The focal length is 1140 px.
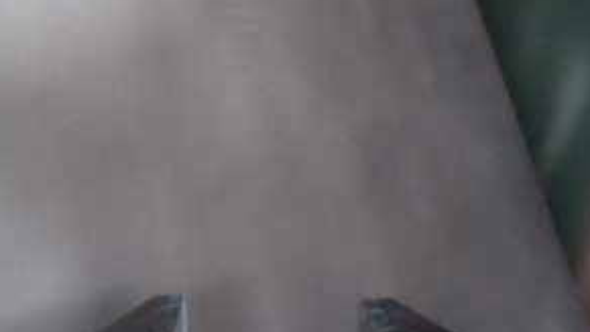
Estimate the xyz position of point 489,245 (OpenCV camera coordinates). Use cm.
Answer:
(2.6, 1.1, 15.3)

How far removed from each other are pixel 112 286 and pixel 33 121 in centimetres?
1.5

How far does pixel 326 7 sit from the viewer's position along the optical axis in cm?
13.4

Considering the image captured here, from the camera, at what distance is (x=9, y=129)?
88 mm

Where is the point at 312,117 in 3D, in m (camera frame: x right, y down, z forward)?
(0.002, -0.005, 0.125)

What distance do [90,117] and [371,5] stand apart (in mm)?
57

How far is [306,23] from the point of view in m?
0.129

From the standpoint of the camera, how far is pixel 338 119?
130 mm

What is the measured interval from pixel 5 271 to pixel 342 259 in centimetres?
4.7

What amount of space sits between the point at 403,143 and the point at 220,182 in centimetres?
3.8

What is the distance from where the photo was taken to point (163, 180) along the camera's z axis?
0.103 metres

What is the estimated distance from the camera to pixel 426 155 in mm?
145

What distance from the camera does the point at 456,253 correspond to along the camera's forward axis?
144 mm

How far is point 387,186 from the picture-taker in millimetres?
135

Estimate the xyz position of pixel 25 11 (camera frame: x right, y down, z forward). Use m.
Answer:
(-0.022, -0.013, 0.092)

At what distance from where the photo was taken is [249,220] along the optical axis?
11.2 centimetres

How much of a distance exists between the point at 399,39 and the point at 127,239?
62 millimetres
